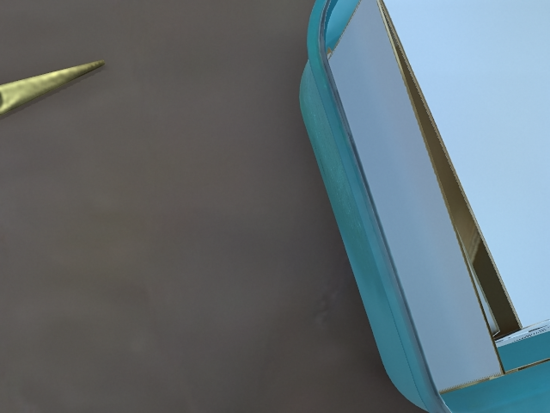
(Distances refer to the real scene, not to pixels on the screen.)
(1) Pixel (x=453, y=114) is how far from pixel (x=549, y=168)?
Solution: 1.0 inches
(2) How distant is pixel (x=493, y=274) from pixel (x=534, y=261)?
Solution: 3.9 inches
(3) is the camera less than 9 inches away from pixel (x=549, y=168)
Solution: No
(4) Give me the range from the camera to pixel (x=534, y=261).
Solution: 16.2 inches
(5) So how far away from us is pixel (x=461, y=312) in this picture?
Solution: 17.1 inches
